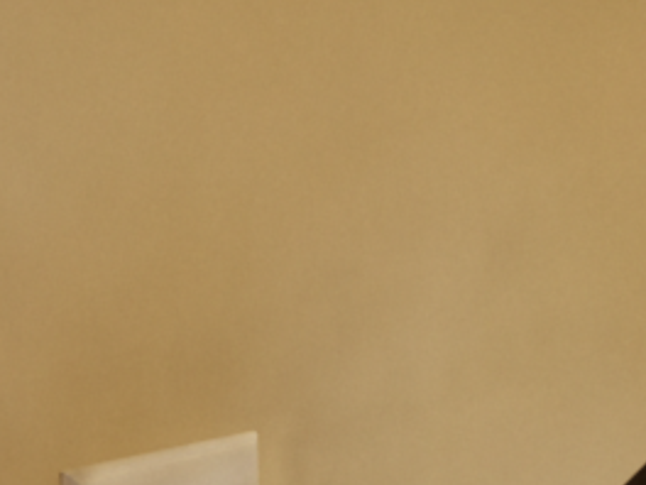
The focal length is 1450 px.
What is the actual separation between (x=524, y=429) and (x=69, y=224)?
24.1cm

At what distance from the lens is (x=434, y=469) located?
1.834 ft

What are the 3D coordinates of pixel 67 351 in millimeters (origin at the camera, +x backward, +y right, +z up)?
(-435, -77, -33)

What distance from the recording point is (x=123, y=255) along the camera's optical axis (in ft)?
1.472

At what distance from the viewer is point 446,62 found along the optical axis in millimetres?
550

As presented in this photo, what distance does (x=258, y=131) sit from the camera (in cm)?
48.6

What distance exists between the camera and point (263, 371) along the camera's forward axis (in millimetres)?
493

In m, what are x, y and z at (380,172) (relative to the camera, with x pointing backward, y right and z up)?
(-0.528, 0.020, 0.025)

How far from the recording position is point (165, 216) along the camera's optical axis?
0.460m

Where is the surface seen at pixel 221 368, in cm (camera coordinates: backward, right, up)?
(-48.0, -3.4, -4.2)

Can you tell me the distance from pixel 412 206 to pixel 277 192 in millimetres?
68

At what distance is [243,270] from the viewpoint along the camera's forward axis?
484mm

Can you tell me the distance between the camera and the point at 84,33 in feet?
1.426

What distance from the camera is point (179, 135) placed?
0.462 meters

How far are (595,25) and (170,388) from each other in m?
0.255
